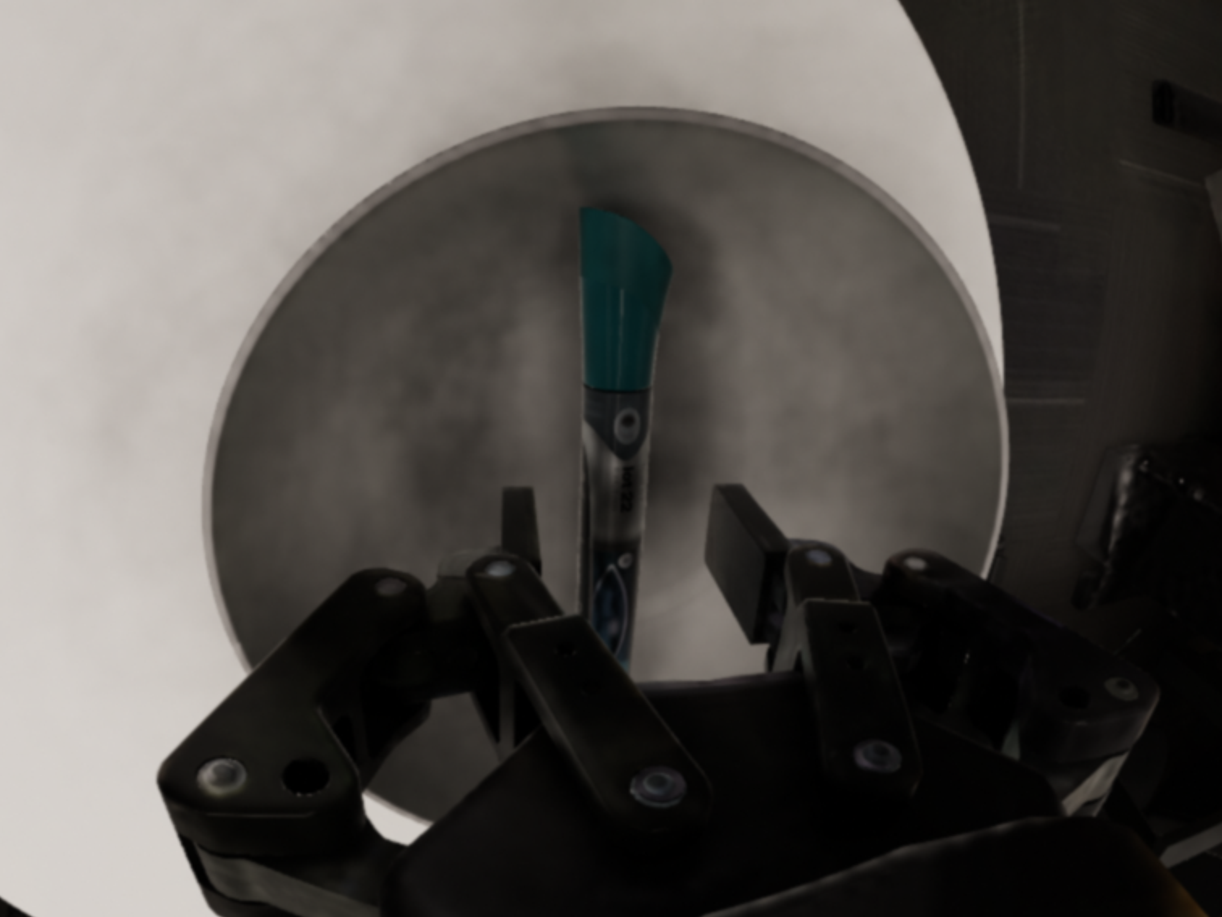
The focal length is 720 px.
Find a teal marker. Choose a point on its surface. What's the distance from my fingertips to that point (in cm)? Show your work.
Where the fingertips would meet: at (620, 519), depth ≈ 16.7 cm
Teal marker: at (616, 552), depth ≈ 16.7 cm
Forward = object depth - fingertip depth = 16.7 - 16.7 = 0.0 cm
Right of the fingertips ≈ -0.1 cm
Down from the fingertips ≈ 0.8 cm
Total distance = √(forward² + right² + down²) = √(0.0² + (-0.1)² + 0.8²) = 0.8 cm
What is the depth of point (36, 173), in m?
0.175
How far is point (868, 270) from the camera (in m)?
0.145
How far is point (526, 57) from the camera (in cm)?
17.4
